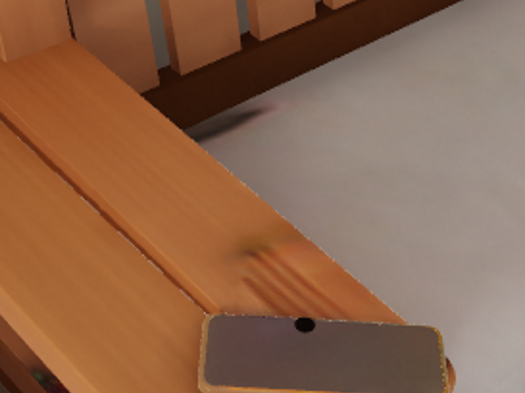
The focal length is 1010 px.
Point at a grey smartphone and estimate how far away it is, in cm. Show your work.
Pixel: (235, 349)
Opposite edges: (200, 354), (446, 367)
Apparent size = √((446 − 200)² + (367 − 354)²) = 246 px
Physical size ≈ 18.6 cm
Distance from the camera = focal length × physical size ÷ apparent size = 1010 × 18.6 ÷ 246 = 76.4 cm
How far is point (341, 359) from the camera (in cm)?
76.4
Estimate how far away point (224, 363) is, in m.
0.752
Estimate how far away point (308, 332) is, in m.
0.780
